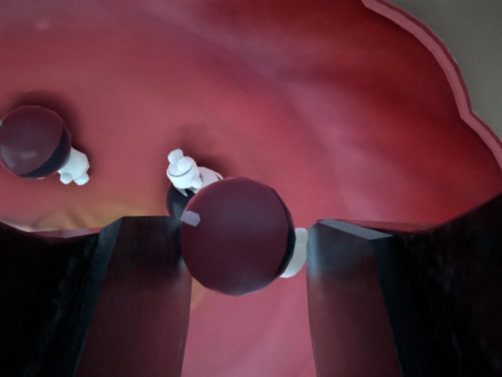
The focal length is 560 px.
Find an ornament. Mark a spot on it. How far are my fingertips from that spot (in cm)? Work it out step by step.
Where the fingertips would meet: pixel (244, 214), depth ~ 10.6 cm
Ornament: pixel (230, 228), depth ~ 9.0 cm
Forward = object depth - fingertip depth = 9.0 - 10.6 = -1.6 cm
Right of the fingertips ~ -0.2 cm
Down from the fingertips ~ 0.1 cm
Straight-line distance = sqrt(forward**2 + right**2 + down**2) = sqrt((-1.6)**2 + (-0.2)**2 + 0.1**2) = 1.6 cm
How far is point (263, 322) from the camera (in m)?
0.211
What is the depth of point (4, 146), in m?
0.151
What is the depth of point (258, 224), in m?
0.091
